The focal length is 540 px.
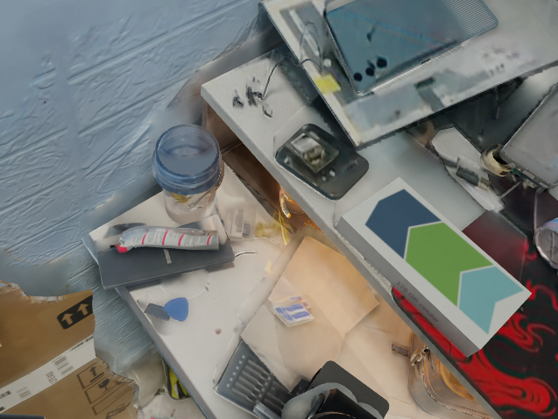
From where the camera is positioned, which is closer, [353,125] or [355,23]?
[353,125]

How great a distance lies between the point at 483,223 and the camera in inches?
22.39

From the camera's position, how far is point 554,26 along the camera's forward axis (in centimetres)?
69.8

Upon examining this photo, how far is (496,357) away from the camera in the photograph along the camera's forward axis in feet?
1.631

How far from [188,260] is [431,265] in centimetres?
28.5

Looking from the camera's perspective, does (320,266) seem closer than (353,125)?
No

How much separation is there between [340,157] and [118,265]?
0.284 meters

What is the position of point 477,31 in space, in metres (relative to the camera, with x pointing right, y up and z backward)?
(0.242, 0.217, -0.662)

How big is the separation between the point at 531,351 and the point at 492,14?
415mm

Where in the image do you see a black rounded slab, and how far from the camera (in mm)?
(322, 163), 563 mm

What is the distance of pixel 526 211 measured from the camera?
58.4 cm

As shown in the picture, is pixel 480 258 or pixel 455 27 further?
pixel 455 27

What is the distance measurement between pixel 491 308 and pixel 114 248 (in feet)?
1.349

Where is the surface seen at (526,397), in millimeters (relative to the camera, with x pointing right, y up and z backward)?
(218, -166, -482)

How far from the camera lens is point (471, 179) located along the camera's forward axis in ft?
1.935

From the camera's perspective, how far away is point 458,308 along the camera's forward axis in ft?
1.593

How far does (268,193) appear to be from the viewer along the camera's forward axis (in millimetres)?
714

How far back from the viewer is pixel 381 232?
0.513 metres
